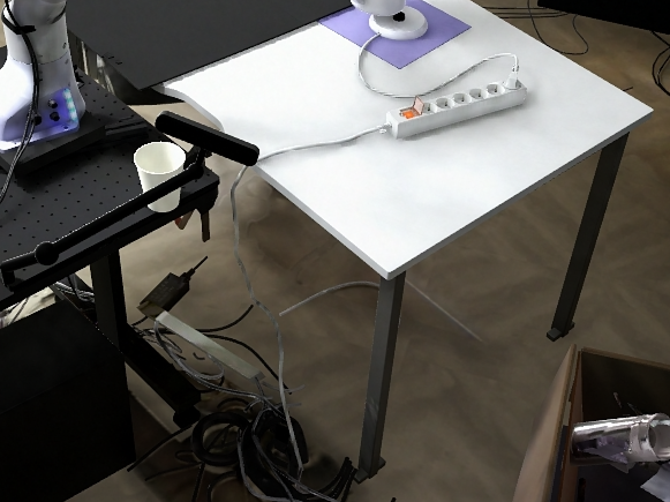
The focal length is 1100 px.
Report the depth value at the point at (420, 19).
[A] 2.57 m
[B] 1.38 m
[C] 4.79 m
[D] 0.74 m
A
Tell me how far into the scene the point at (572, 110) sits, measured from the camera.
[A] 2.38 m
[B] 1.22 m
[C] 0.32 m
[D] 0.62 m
A
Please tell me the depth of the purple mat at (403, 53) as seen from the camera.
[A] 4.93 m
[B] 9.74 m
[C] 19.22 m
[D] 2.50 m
D
